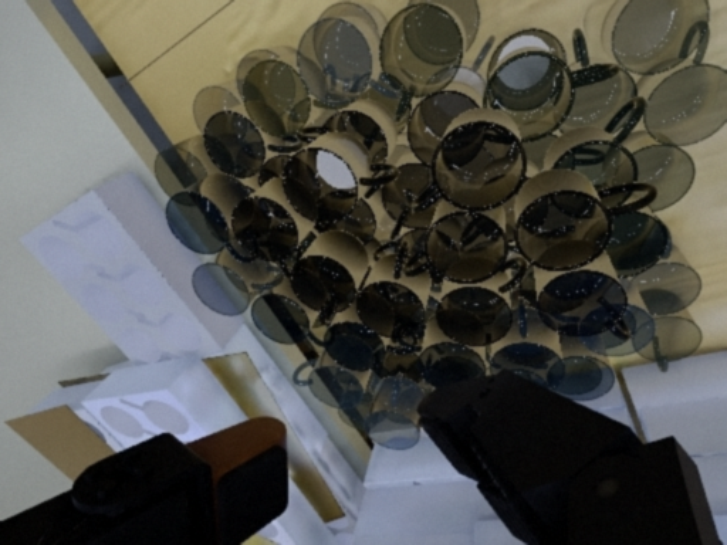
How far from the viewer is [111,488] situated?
9.4 centimetres

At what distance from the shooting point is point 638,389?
1.474ft

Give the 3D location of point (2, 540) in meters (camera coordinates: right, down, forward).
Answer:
(-0.075, 0.056, 0.089)

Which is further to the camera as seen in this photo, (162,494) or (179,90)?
(179,90)

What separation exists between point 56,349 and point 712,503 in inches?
33.40

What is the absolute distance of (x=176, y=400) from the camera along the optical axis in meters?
0.469

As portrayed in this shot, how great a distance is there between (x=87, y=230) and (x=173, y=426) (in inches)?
9.70

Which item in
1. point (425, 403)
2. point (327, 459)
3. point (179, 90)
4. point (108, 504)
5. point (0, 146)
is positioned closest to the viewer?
point (108, 504)

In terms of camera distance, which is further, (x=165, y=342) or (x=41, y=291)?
(x=41, y=291)

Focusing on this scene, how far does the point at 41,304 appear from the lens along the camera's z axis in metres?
0.636

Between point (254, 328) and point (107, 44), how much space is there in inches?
13.55

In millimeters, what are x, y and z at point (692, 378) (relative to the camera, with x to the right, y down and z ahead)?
(329, 106, 431)

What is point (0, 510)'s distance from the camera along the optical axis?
1.214m

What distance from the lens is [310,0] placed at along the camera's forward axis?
1.212 feet

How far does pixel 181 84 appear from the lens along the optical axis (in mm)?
441

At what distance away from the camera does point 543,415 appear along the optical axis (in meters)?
0.084

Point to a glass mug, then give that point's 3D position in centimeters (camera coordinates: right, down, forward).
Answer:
(538, 74), at (12.6, -14.3, 31.0)

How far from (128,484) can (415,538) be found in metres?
0.425
